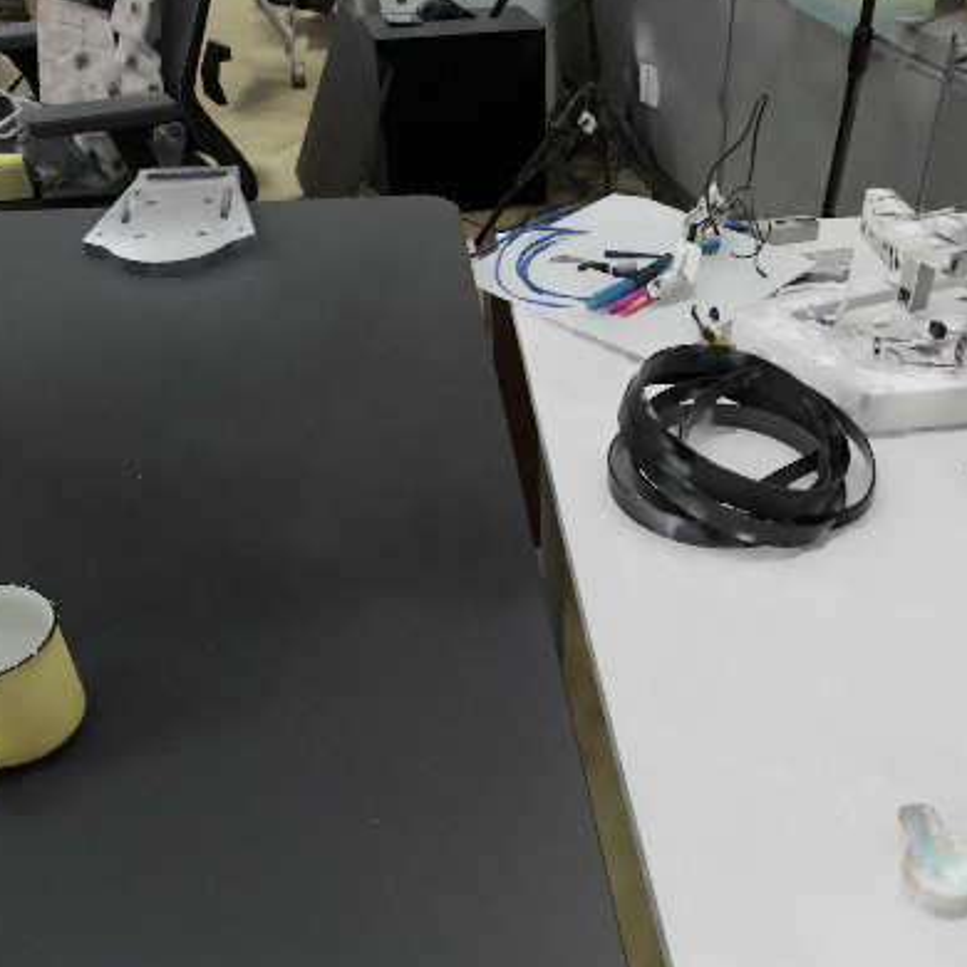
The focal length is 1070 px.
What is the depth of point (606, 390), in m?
1.119
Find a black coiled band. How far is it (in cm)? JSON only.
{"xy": [762, 422], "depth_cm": 105.9}
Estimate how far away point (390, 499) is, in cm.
92.7
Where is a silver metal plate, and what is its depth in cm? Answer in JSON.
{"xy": [192, 224], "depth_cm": 127.8}
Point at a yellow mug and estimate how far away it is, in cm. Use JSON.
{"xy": [16, 683], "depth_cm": 65.6}
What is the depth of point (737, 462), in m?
1.031
